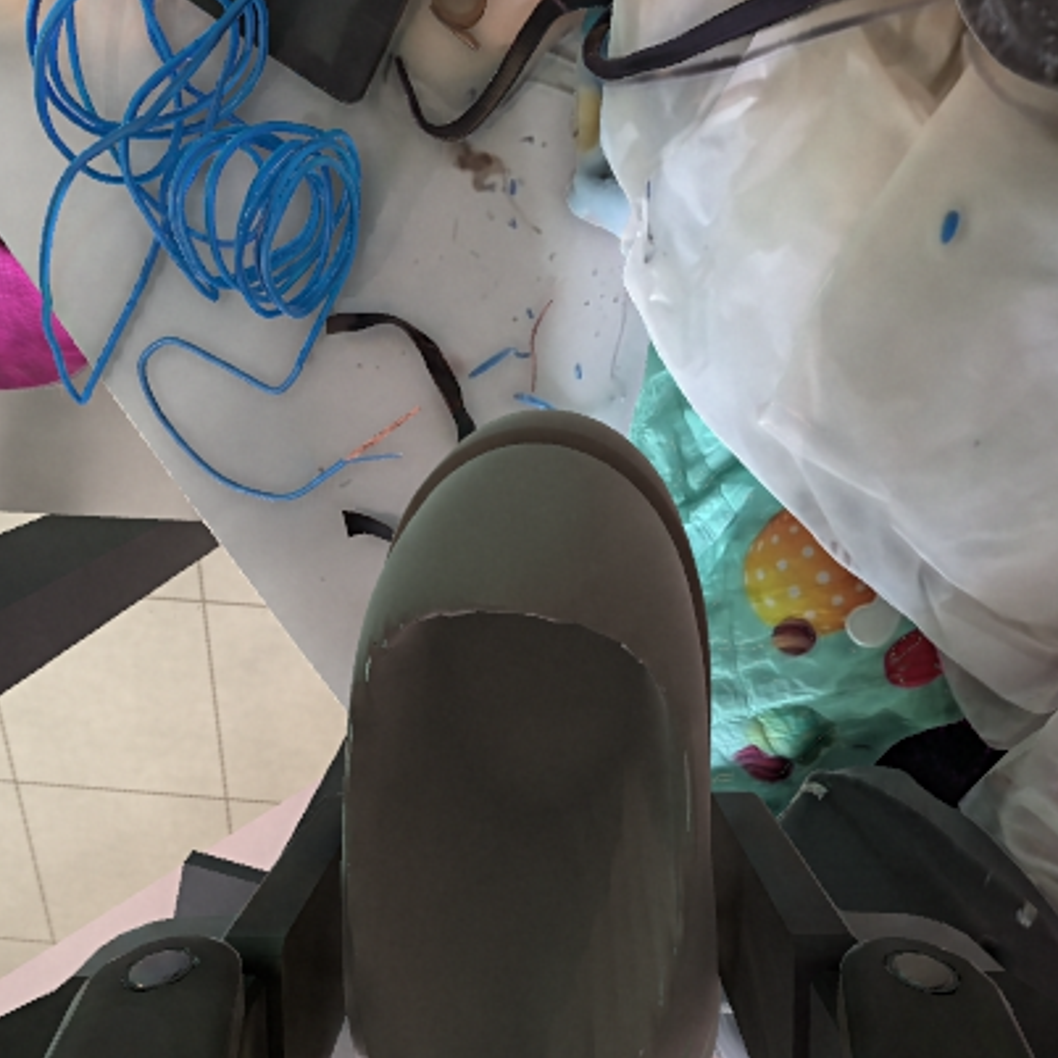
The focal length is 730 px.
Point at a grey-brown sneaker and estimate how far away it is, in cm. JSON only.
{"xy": [464, 948], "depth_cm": 8.6}
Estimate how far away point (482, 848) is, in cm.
9.8
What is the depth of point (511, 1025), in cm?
8.1
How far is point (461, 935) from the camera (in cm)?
8.8
